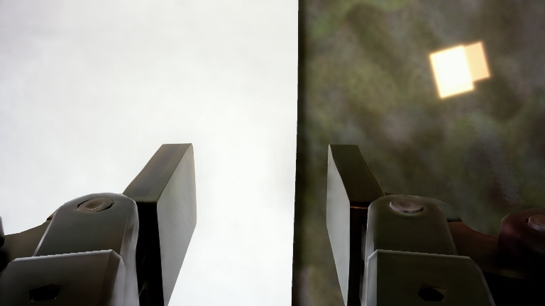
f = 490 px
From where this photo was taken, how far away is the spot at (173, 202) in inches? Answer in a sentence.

In this image, the depth of the spot at (173, 202) is roughly 3.8 inches.

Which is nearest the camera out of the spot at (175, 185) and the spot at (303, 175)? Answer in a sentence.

Looking at the spot at (175, 185) and the spot at (303, 175), the camera sits closer to the spot at (175, 185).

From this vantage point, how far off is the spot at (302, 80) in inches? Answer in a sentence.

In this image, the depth of the spot at (302, 80) is roughly 5.8 inches.

